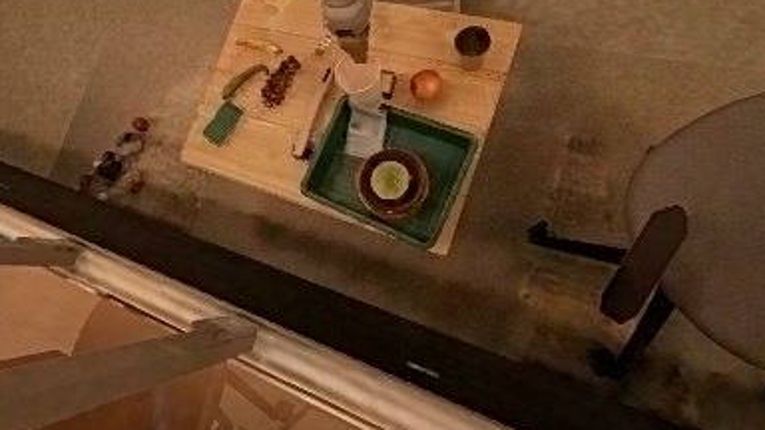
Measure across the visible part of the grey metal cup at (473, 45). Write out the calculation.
Physical size ≈ 10.0 cm
Edges: (473, 25), (473, 71)
Size in pixels = 71 − 25 = 46 px
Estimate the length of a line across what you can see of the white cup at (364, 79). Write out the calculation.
Physical size ≈ 11.6 cm
Edges: (342, 58), (382, 97)
Size in pixels = √((382 − 342)² + (97 − 58)²) = 56 px
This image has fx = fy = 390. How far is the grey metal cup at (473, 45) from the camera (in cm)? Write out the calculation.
Distance from the camera = focal length × physical size ÷ size in pixels = 390 × 10.0 ÷ 46 = 84.8 cm
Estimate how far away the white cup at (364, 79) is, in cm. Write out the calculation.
Distance from the camera = focal length × physical size ÷ size in pixels = 390 × 11.6 ÷ 56 = 80.8 cm
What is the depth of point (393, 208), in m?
0.897
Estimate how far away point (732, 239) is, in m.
0.677
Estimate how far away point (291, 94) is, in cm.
108.3
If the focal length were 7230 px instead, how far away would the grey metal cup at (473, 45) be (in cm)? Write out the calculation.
Distance from the camera = focal length × physical size ÷ size in pixels = 7230 × 10.0 ÷ 46 = 1571.7 cm
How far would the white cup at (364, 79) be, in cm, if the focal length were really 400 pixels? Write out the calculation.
Distance from the camera = focal length × physical size ÷ size in pixels = 400 × 11.6 ÷ 56 = 82.9 cm
